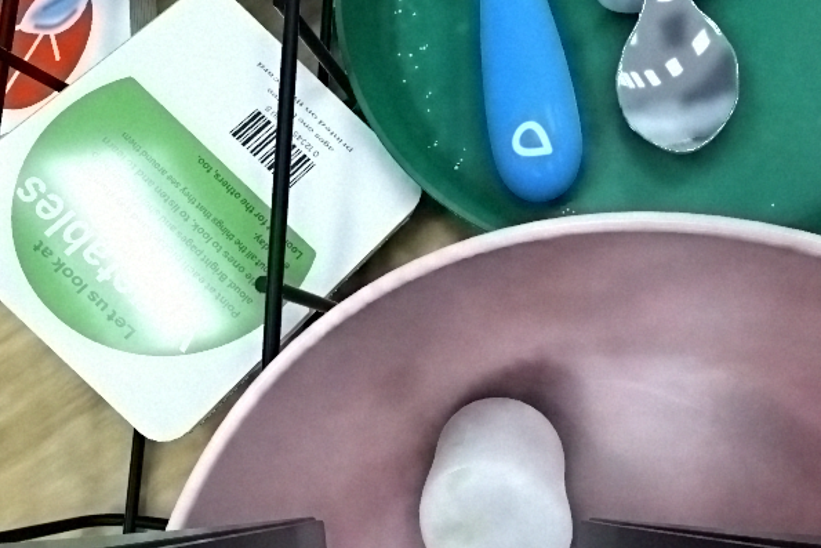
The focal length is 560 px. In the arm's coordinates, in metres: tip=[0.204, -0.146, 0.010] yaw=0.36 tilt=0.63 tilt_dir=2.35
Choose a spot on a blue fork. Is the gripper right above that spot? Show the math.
Blue fork: pixel (508, 36)
Spot straight below the gripper: (481, 513)
Error right in the image ~ 0.005 m
Error up in the image ~ 0.117 m
Image right, in the arm's axes = (cos(yaw), sin(yaw)) = (cos(0.36), sin(0.36)) = (0.936, 0.352)
Image up, in the arm's axes = (-sin(yaw), cos(yaw)) = (-0.352, 0.936)
Move = error right * image right + error up * image up = 0.005 * (0.936, 0.352) + 0.117 * (-0.352, 0.936) = (-0.037, 0.111) m
Target = tip + move = (0.204, -0.146) + (-0.037, 0.111) = (0.167, -0.035) m
Distance to move = sqrt((-0.037)**2 + 0.111**2) = 0.117 m
Lined up (within 0.02 m)? 0.117 >= 0.02, so no
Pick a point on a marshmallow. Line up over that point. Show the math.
Marshmallow: pixel (496, 482)
Spot straight below the gripper: (481, 513)
Error right in the image ~ 0.003 m
Error up in the image ~ 0.006 m
Image right, in the arm's axes = (cos(yaw), sin(yaw)) = (cos(0.36), sin(0.36)) = (0.936, 0.352)
Image up, in the arm's axes = (-sin(yaw), cos(yaw)) = (-0.352, 0.936)
Move = error right * image right + error up * image up = 0.003 * (0.936, 0.352) + 0.006 * (-0.352, 0.936) = (0.001, 0.007) m
Target = tip + move = (0.204, -0.146) + (0.001, 0.007) = (0.205, -0.139) m
Distance to move = sqrt(0.001**2 + 0.007**2) = 0.007 m
Lined up to begin with (within 0.02 m)? 0.007 < 0.02, so yes
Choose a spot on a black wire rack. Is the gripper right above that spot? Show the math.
Black wire rack: pixel (286, 113)
Spot straight below the gripper: (481, 513)
Error right in the image ~ -0.039 m
Error up in the image ~ 0.085 m
Image right, in the arm's axes = (cos(yaw), sin(yaw)) = (cos(0.36), sin(0.36)) = (0.936, 0.352)
Image up, in the arm's axes = (-sin(yaw), cos(yaw)) = (-0.352, 0.936)
Move = error right * image right + error up * image up = -0.039 * (0.936, 0.352) + 0.085 * (-0.352, 0.936) = (-0.066, 0.066) m
Target = tip + move = (0.204, -0.146) + (-0.066, 0.066) = (0.138, -0.080) m
Distance to move = sqrt((-0.066)**2 + 0.066**2) = 0.093 m
Lined up (within 0.02 m)? 0.093 >= 0.02, so no
